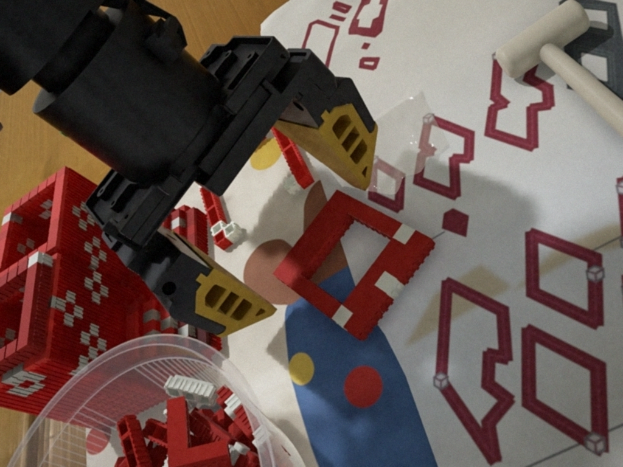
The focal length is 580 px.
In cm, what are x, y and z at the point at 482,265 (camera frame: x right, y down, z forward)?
(7.6, 1.4, 25.8)

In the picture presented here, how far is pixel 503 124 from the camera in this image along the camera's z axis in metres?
0.288

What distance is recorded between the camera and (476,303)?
0.826 ft

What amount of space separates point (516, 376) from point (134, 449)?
175 millimetres

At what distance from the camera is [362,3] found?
1.354 ft

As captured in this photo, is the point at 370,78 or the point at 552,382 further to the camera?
the point at 370,78

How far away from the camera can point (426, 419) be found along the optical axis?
0.240 m

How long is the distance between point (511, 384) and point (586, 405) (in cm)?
2.8

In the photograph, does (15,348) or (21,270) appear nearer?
(15,348)

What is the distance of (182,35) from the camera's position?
0.217m

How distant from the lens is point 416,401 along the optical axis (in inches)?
9.67

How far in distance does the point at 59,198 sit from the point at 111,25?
154 mm

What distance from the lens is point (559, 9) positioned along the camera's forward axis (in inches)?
10.95

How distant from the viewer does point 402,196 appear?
11.89 inches

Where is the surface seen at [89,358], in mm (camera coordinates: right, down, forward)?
(-110, 62, 288)

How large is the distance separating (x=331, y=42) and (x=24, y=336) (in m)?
0.266
